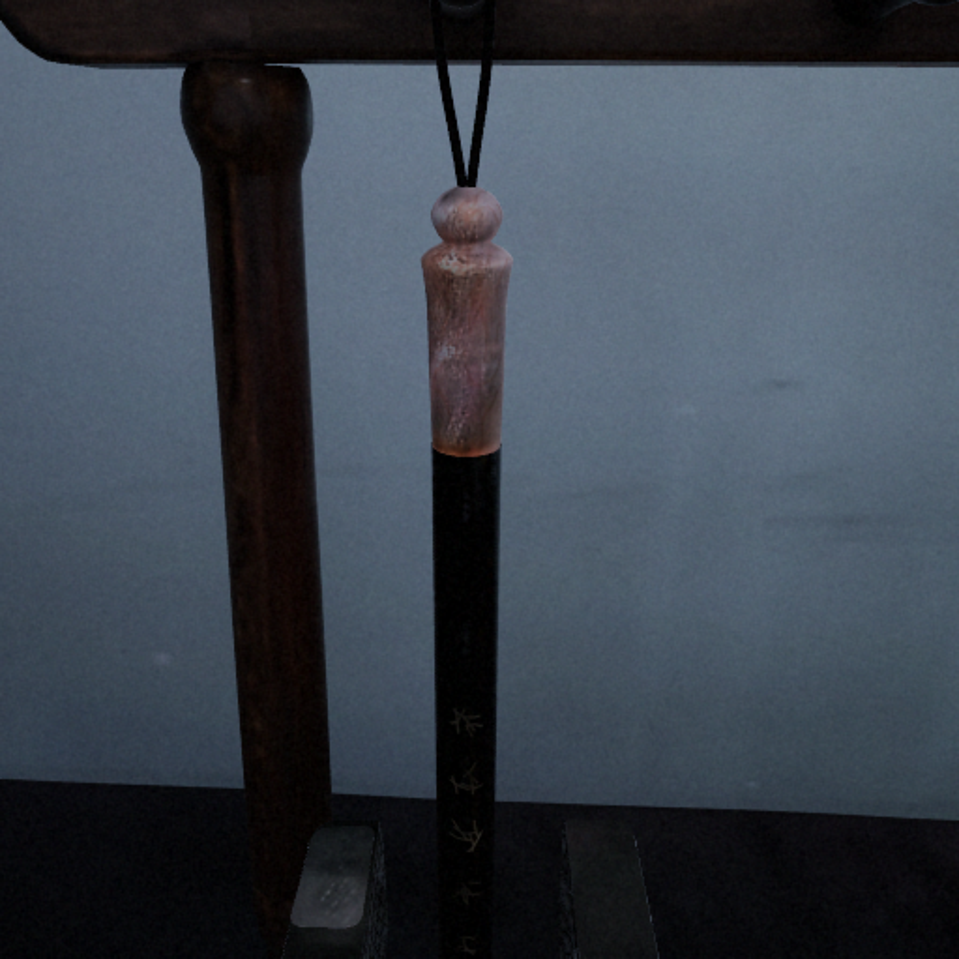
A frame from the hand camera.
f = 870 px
Is the arm lined up on the black hanging brush seen at x=472, y=538, give or take 2.7 cm?
A: Yes
B: No
B
Still short of the black hanging brush seen at x=472, y=538 after the jaws advance 2.4 cm straight ahead?
A: Yes
B: No
B
the 3d offset from hand to point x=720, y=907 in hand frame
A: right: 10.7 cm / up: 24.2 cm / forward: 19.9 cm
B: left: 10.7 cm / down: 24.2 cm / forward: 19.9 cm
C: right: 10.7 cm / down: 24.2 cm / forward: 19.9 cm
D: left: 10.7 cm / up: 24.2 cm / forward: 19.9 cm
C
